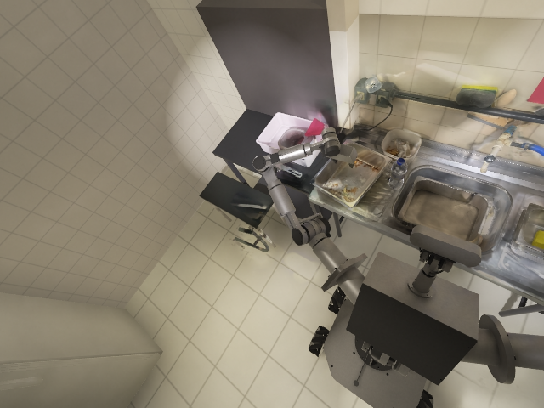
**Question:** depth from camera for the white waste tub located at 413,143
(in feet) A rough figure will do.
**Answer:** 4 feet

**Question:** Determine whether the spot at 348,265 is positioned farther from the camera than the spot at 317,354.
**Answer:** no

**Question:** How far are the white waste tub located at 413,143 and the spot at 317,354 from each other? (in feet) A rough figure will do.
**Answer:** 5 feet

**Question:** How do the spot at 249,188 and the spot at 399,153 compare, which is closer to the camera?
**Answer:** the spot at 399,153

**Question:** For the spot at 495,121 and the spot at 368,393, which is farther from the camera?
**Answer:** the spot at 368,393

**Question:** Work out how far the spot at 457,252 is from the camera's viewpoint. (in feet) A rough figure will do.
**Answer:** 2 feet

